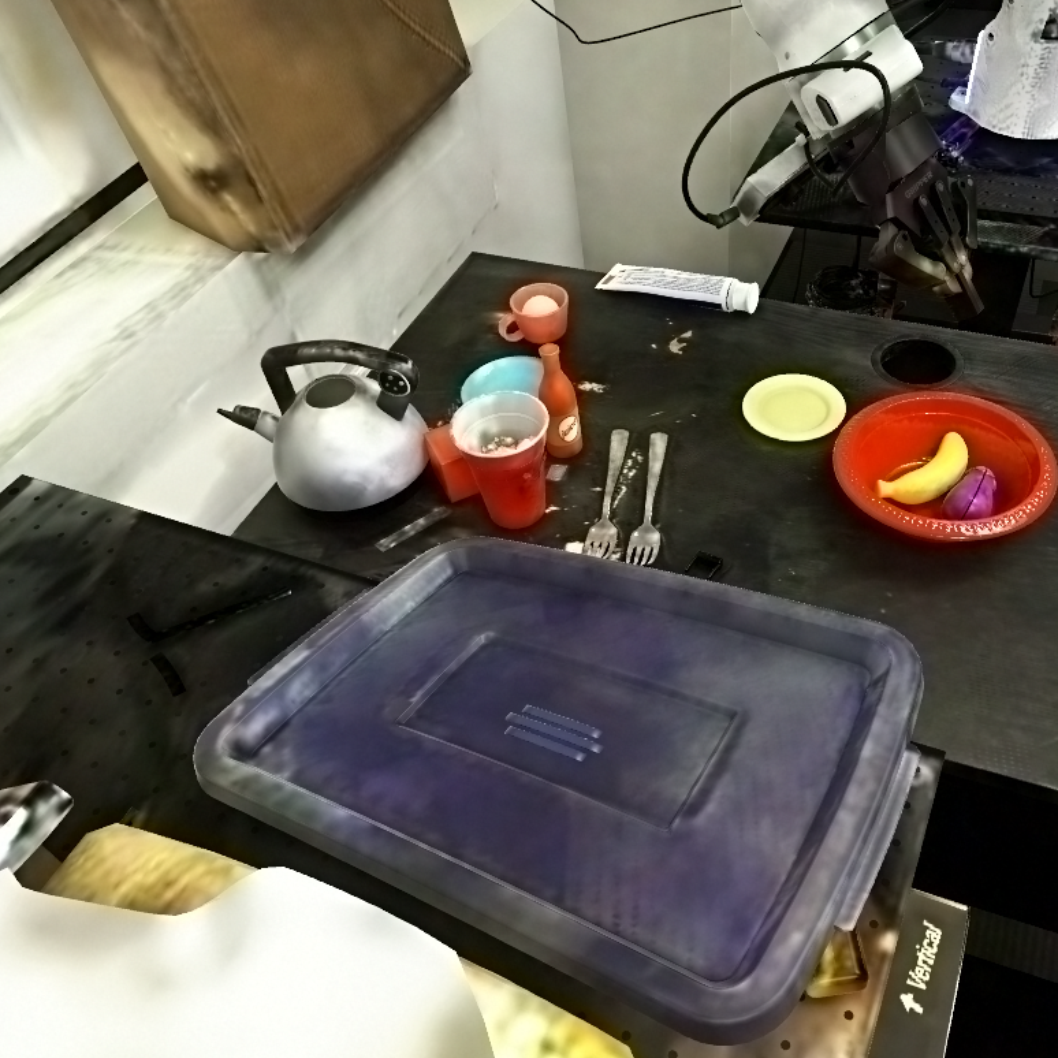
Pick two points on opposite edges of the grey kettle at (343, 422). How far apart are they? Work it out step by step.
Actual span ≈ 16.0 cm
Edges: (281, 346), (407, 500)
Apparent span = √((407 - 281)² + (500 - 346)²) = 199 px
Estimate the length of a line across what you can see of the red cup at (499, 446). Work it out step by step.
Actual span ≈ 11.4 cm
Edges: (499, 390), (499, 526)
Apparent span = 526 - 390 = 136 px
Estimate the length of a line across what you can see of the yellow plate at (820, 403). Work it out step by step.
Actual span ≈ 9.6 cm
Edges: (742, 408), (845, 408)
Apparent span = 845 - 742 = 103 px
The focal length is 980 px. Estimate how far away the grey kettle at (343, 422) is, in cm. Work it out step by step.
Depth = focal length × actual span / apparent span = 980 × 16.0 / 199 = 78.8 cm
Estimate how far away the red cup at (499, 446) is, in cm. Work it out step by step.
Depth = focal length × actual span / apparent span = 980 × 11.4 / 136 = 82.1 cm
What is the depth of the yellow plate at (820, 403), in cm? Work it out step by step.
Depth = focal length × actual span / apparent span = 980 × 9.6 / 103 = 91.3 cm
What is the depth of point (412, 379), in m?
0.80
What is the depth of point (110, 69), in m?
1.05
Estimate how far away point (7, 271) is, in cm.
109.7
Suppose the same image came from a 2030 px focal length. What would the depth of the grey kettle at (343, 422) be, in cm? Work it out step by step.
Depth = focal length × actual span / apparent span = 2030 × 16.0 / 199 = 163.2 cm
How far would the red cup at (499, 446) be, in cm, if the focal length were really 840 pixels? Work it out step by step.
Depth = focal length × actual span / apparent span = 840 × 11.4 / 136 = 70.4 cm
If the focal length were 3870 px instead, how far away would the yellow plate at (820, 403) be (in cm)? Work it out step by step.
Depth = focal length × actual span / apparent span = 3870 × 9.6 / 103 = 360.7 cm
